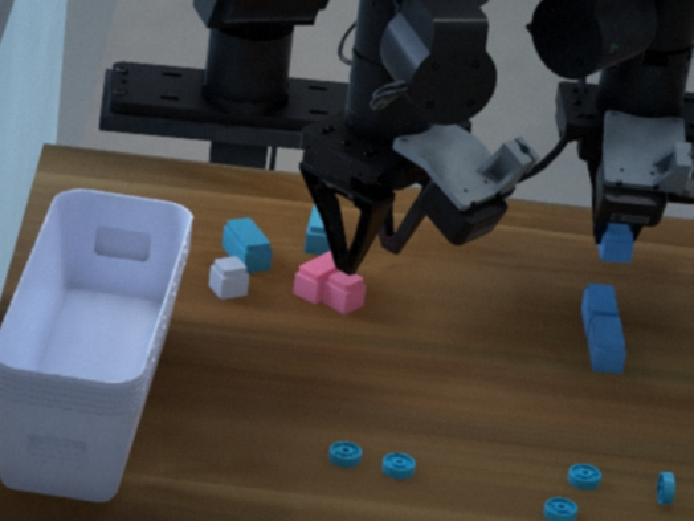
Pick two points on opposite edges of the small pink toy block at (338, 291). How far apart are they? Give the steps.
True size ≈ 2.7 cm
Endpoints: (324, 290), (363, 295)
Apparent size = √((363 - 324)² + (295 - 290)²) = 39 px
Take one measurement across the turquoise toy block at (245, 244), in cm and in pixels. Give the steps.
True size ≈ 4.4 cm
Endpoints: (227, 222), (267, 270)
Apparent size = √((267 - 227)² + (270 - 222)²) = 62 px
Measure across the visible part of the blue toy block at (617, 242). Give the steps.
True size ≈ 2.2 cm
Endpoints: (601, 241), (634, 244)
Apparent size = √((634 - 601)² + (244 - 241)²) = 33 px
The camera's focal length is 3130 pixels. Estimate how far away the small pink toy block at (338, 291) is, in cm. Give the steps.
Depth = focal length × true size / apparent size = 3130 × 2.7 / 39 = 216.7 cm
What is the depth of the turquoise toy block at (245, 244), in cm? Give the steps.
Depth = focal length × true size / apparent size = 3130 × 4.4 / 62 = 222.1 cm
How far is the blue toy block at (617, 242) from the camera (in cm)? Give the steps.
Depth = focal length × true size / apparent size = 3130 × 2.2 / 33 = 208.7 cm
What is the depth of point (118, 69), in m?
2.335
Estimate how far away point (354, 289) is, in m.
2.081
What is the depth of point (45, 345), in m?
1.961
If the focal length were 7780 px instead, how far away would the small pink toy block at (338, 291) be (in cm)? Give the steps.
Depth = focal length × true size / apparent size = 7780 × 2.7 / 39 = 538.6 cm
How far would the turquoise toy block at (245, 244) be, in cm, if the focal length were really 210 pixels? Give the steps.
Depth = focal length × true size / apparent size = 210 × 4.4 / 62 = 14.9 cm
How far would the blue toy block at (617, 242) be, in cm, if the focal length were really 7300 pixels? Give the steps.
Depth = focal length × true size / apparent size = 7300 × 2.2 / 33 = 486.7 cm
